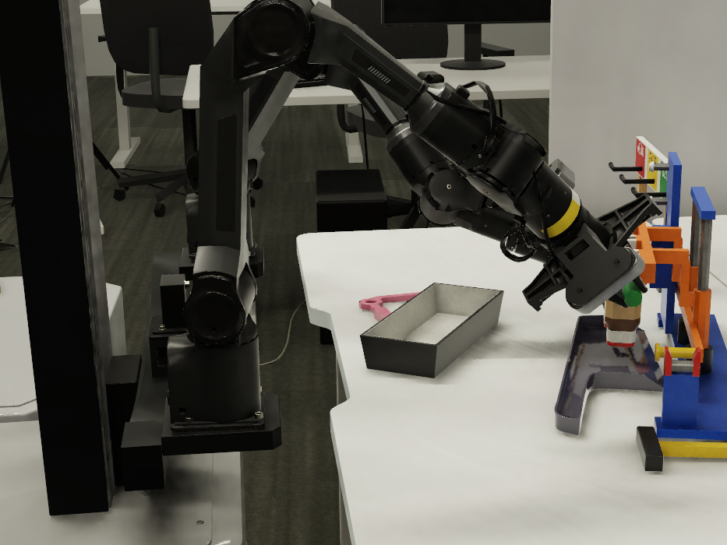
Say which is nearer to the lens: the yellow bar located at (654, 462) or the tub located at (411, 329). yellow bar
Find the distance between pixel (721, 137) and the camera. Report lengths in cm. 236
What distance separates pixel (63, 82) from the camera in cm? 150
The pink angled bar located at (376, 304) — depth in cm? 186
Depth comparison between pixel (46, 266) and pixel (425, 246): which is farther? pixel (425, 246)
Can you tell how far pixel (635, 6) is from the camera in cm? 228
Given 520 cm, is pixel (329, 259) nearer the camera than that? yes
